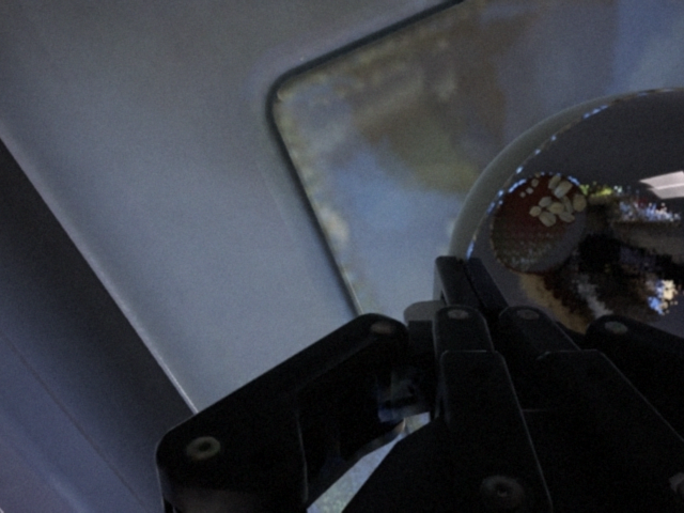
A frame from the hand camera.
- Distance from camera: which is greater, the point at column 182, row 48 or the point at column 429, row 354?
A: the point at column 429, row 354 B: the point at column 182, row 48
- B: the point at column 182, row 48
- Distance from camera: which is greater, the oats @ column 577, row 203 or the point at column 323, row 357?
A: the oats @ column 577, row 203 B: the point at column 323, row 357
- A: the oats @ column 577, row 203
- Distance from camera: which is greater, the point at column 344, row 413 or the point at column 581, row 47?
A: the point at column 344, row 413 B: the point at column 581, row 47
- B: the point at column 581, row 47
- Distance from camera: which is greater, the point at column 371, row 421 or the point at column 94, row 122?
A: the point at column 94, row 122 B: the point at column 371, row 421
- A: the point at column 94, row 122
